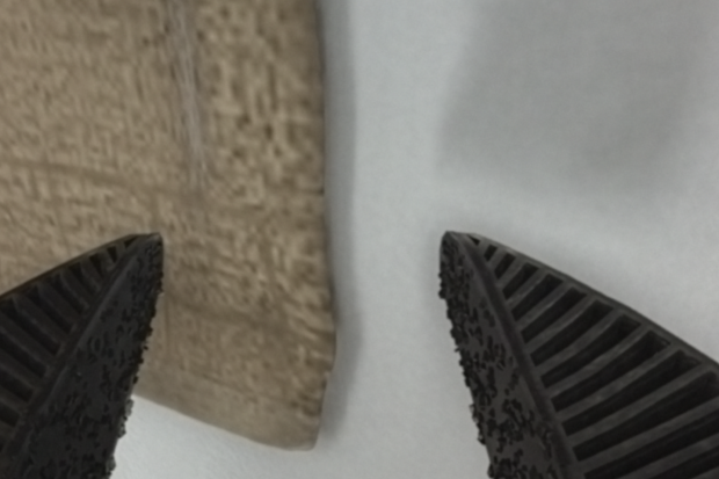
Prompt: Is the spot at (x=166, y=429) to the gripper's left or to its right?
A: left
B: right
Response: A: left

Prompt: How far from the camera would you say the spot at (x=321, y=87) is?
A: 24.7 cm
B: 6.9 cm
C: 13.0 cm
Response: C: 13.0 cm

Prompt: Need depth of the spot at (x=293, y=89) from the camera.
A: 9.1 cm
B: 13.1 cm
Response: B: 13.1 cm

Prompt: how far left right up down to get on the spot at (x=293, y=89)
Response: left: 0.2 cm, then up: 1.8 cm

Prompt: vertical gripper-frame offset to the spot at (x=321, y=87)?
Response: up: 1.9 cm

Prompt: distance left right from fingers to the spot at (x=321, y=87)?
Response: right: 0.3 cm

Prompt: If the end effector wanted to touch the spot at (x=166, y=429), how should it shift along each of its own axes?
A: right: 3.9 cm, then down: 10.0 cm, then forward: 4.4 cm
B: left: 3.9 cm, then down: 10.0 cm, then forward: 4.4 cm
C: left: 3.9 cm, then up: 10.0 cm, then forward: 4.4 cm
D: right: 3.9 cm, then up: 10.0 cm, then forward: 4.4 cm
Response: B: left: 3.9 cm, then down: 10.0 cm, then forward: 4.4 cm

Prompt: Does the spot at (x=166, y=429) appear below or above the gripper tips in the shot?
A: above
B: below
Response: B: below

